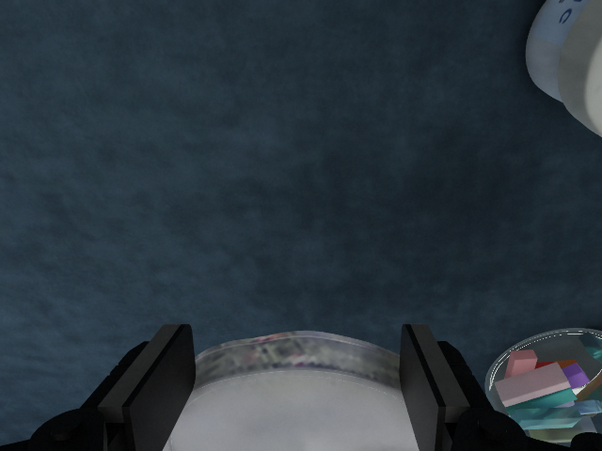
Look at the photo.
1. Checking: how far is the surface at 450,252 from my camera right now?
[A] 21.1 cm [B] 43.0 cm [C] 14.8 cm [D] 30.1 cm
A
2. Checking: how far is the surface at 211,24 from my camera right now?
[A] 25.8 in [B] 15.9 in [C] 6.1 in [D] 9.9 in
C
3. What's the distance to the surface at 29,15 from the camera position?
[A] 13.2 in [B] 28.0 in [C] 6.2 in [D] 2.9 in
C
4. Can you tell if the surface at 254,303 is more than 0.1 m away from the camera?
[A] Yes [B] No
A
